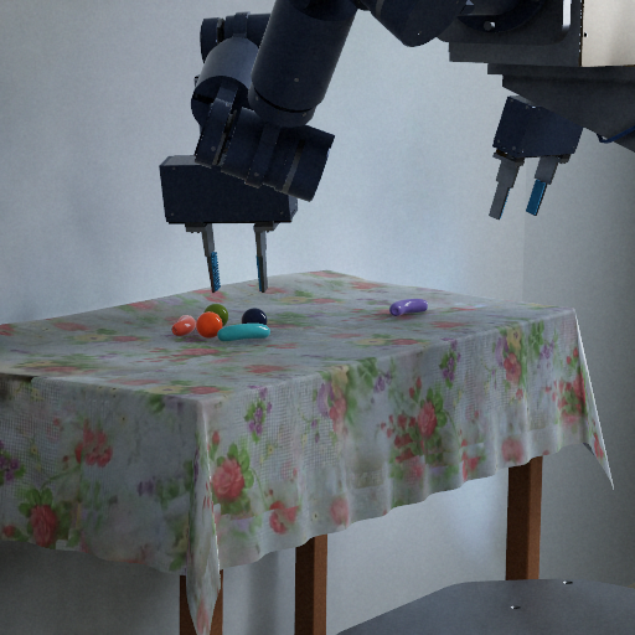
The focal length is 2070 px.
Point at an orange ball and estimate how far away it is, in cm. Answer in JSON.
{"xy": [205, 329], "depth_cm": 254.6}
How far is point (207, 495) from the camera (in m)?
2.175
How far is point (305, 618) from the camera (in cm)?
310.2
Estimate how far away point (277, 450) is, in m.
2.286
